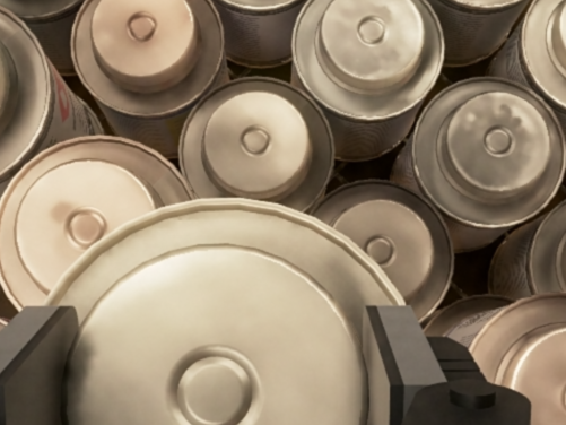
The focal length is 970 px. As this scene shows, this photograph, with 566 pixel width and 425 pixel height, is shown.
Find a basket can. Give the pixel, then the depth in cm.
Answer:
(366, 46), 39.6 cm

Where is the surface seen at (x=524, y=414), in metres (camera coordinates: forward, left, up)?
(0.096, -0.024, -0.020)

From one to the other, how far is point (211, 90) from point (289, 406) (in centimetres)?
29.0

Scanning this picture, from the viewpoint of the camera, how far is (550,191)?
16.00 inches

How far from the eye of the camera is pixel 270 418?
0.433ft

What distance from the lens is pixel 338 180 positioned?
49.0cm

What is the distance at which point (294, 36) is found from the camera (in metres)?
0.415

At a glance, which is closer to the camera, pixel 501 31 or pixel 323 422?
pixel 323 422

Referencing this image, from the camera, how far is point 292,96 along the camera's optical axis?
41.2 cm

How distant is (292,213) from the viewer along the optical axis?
0.157 metres

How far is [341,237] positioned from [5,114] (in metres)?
0.179

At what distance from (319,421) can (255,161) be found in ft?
0.855

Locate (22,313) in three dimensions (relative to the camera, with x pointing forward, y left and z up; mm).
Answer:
(137, 37, -14)

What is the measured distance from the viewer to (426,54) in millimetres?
416

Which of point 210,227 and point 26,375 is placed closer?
point 26,375

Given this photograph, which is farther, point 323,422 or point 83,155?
point 83,155

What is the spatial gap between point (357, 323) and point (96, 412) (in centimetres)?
4.4

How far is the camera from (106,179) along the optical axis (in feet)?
0.939
